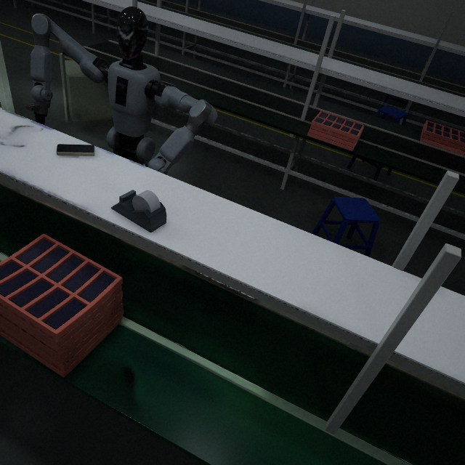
How far are the black tape dispenser near (136,208) and the red tray near (60,275) from each other?
Roughly 0.39 m.

Is the black tape dispenser near (136,208) small enough across to fit a 0.4 m opening? (yes/no)
Yes.

Say the depth of the black tape dispenser near (136,208).
The depth is 1.35 m.

What's the depth of the red tray near (60,275) in this frame?
It's roughly 1.44 m from the lens.

